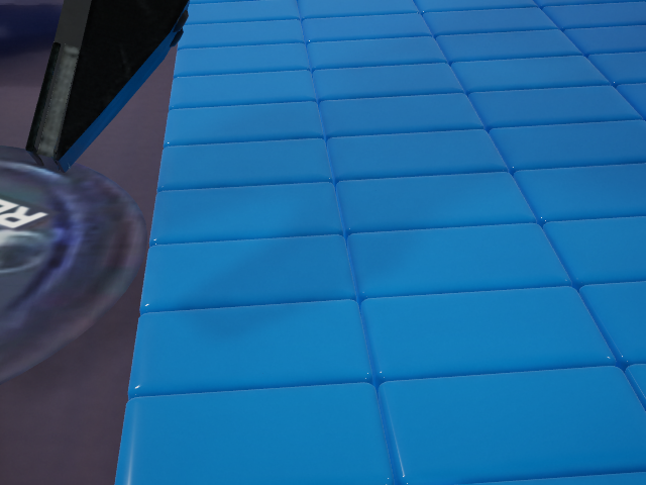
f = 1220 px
Q: Estimate the distance that separates the surface at x=165, y=367 and the surface at x=143, y=68. (in inches) A rough figure will do. Leave out the unit.
A: 3
Q: Is the surface at x=614, y=176 located more distant from the camera compared to the surface at x=143, y=68? Return a boolean.
A: true
Q: nearer the camera? the surface at x=142, y=344 or the surface at x=307, y=5
A: surface at x=142, y=344
Q: Looking at this photo, what's the depth of the surface at x=220, y=189 in inches? A rough figure will do. Leave out the unit.
A: 14
Q: If you stretched a string from the surface at x=220, y=189 straight to the surface at x=307, y=5, how long would it be in inches? A rough figure will do. Leave out the unit.
A: 8
Q: what's the real distance the surface at x=614, y=176 to the surface at x=142, y=344
(in inches) A rough figure will do. Leave out the unit.
A: 6
Q: Looking at this photo, what's the depth of the surface at x=159, y=59 in inches? A rough figure will do. Leave out the unit.
A: 10
